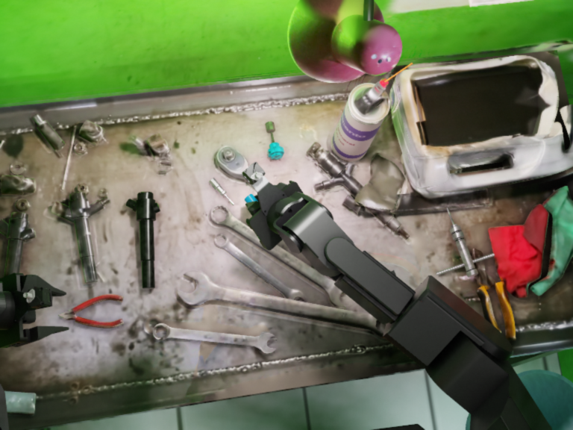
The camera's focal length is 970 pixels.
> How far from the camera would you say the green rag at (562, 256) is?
Maybe 1.67 meters.
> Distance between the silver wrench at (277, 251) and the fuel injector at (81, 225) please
Looks like 0.33 meters.
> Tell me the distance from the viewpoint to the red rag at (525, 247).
It's roughly 1.68 meters from the lens.
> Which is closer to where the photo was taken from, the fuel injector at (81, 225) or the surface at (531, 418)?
The surface at (531, 418) is closest.
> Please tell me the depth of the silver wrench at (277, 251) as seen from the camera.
The silver wrench at (277, 251) sits about 1.64 meters away.
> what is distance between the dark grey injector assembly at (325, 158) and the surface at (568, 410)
Best guess: 0.92 meters.
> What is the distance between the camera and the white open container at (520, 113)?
Approximately 1.68 meters.
